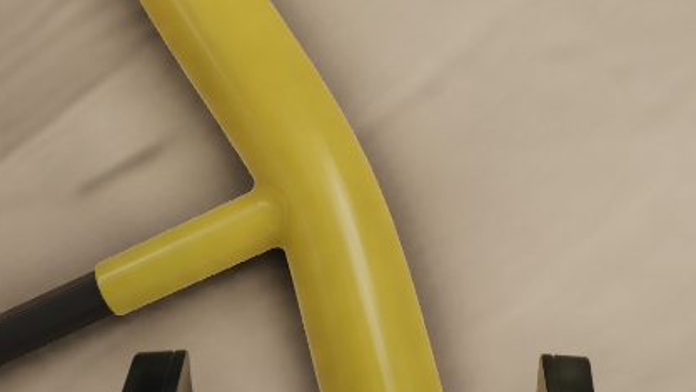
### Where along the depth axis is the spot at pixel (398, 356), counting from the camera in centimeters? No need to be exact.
18 centimetres.

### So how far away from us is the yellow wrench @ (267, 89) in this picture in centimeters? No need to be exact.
19 centimetres.

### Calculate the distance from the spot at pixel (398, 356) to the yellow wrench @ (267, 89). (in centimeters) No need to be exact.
5 centimetres.

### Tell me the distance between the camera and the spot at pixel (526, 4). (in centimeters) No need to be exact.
21 centimetres.

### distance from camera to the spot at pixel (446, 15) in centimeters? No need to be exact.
21 centimetres.

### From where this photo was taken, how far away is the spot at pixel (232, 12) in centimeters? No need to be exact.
19 centimetres.

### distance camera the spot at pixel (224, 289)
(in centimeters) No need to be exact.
21 centimetres.

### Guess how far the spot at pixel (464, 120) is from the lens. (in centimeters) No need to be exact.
21 centimetres.

